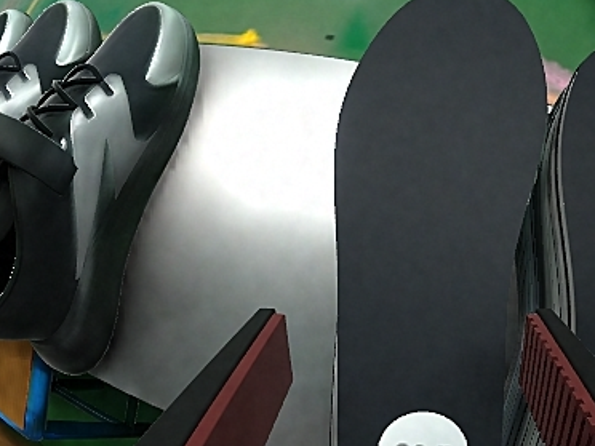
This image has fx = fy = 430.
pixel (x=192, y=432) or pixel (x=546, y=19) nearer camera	Pixel (x=192, y=432).
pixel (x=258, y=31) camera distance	317mm.
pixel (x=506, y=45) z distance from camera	147mm.
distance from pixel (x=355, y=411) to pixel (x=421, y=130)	98mm.
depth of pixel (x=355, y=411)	129mm.
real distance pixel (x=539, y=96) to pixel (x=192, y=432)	153mm.
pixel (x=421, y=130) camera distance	146mm.
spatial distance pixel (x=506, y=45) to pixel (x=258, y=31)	218mm.
